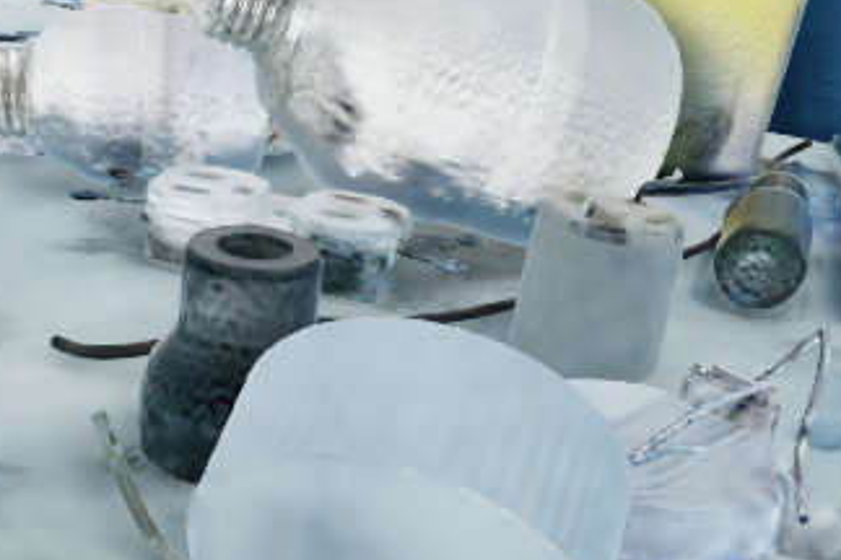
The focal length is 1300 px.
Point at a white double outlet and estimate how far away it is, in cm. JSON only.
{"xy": [177, 208], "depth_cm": 32.1}
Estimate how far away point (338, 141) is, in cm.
32.3
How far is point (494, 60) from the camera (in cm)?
31.1
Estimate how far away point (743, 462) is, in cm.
23.4
